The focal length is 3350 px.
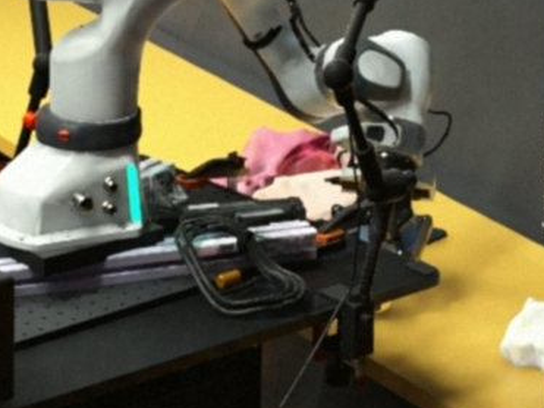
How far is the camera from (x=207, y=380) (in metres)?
4.049

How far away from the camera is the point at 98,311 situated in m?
4.053

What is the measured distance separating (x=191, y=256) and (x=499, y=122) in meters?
0.978

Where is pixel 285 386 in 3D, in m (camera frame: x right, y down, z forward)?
(0.019, 0.264, 4.850)

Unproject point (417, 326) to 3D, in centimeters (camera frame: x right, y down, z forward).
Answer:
(19.6, 16.5, 452.2)

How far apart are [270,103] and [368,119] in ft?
3.025

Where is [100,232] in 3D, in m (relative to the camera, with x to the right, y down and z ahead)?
(-0.211, 0.035, 4.114)

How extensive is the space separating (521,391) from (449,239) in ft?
1.829

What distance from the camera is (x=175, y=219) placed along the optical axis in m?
4.281

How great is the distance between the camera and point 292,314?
4090 mm

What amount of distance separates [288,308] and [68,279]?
0.272 meters

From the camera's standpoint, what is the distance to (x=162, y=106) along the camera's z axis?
5382mm

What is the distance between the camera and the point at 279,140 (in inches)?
194.16

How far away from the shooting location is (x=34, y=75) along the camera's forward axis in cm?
444.5

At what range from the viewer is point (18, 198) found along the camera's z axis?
13.437 ft

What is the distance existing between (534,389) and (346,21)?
1.096 metres

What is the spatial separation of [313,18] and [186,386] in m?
1.425

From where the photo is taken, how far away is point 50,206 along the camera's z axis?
4.085 m
